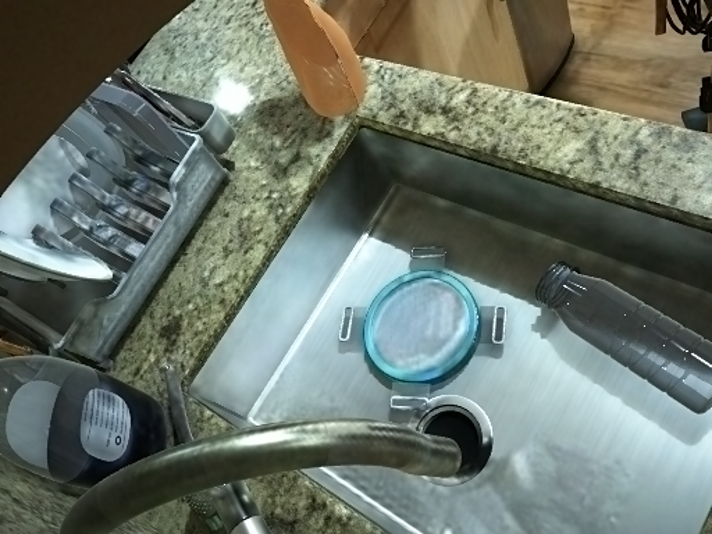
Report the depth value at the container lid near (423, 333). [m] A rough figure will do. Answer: 0.83
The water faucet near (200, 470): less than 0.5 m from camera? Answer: yes
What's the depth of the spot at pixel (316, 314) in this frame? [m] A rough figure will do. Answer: 0.92
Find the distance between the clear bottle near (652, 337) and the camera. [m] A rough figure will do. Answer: 0.67
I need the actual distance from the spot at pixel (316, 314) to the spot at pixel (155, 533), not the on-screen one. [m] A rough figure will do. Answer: 0.35
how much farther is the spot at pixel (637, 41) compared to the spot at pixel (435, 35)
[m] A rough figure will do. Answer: 0.45
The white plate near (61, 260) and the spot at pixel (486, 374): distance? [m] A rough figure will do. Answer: 0.52
